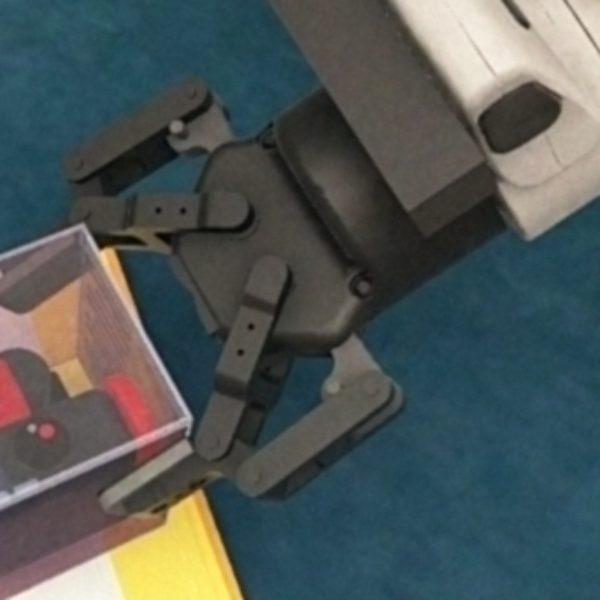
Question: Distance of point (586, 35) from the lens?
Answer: 16.3 inches

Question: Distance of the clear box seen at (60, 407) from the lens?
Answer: 17.3 inches

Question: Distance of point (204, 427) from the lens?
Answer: 17.7 inches

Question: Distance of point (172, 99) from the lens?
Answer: 19.0 inches

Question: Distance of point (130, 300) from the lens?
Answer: 23.6 inches

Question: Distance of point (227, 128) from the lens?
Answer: 19.0 inches

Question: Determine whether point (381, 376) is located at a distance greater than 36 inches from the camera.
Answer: No

